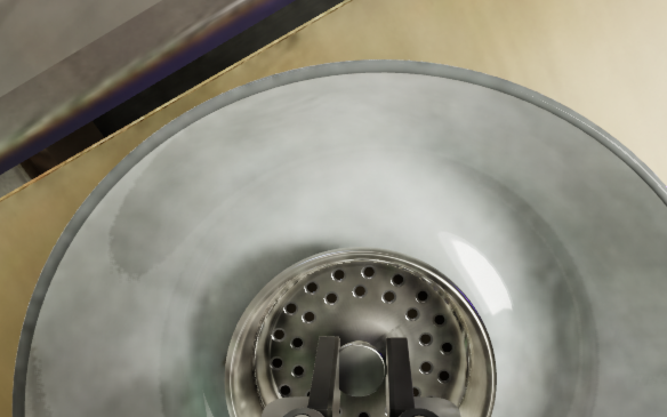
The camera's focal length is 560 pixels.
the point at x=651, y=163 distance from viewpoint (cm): 19.7
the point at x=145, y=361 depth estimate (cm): 18.3
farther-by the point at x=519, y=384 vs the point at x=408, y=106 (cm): 4.0
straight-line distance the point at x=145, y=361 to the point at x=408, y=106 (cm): 11.6
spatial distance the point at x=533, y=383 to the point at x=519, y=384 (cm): 0.5
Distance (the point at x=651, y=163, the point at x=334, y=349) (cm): 13.3
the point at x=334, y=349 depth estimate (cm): 17.3
